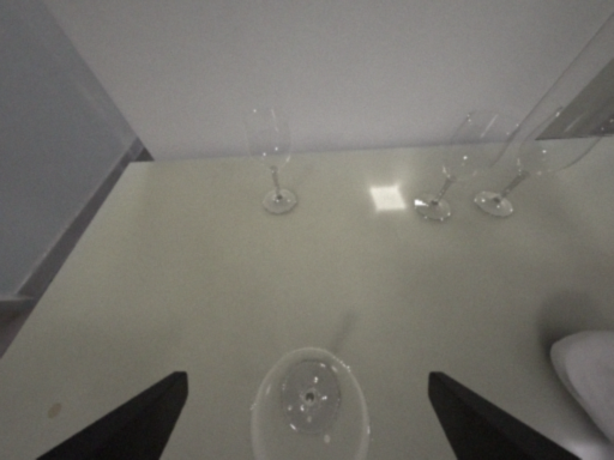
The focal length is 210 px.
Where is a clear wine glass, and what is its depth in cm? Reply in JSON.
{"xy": [569, 135], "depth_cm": 22.2}
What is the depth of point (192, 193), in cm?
36.0
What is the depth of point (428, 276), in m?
0.266
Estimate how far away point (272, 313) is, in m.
0.242
